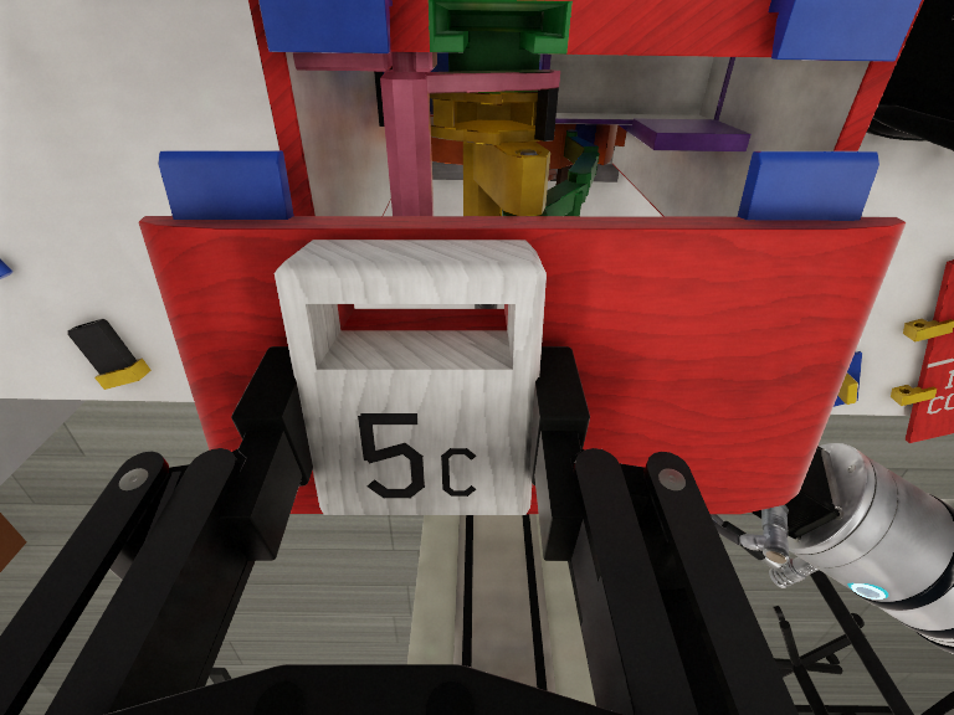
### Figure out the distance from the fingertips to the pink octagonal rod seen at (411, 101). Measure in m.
0.079 m.

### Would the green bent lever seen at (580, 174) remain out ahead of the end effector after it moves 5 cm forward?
Yes.

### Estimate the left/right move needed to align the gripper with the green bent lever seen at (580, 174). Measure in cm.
Right by 4.8 cm.

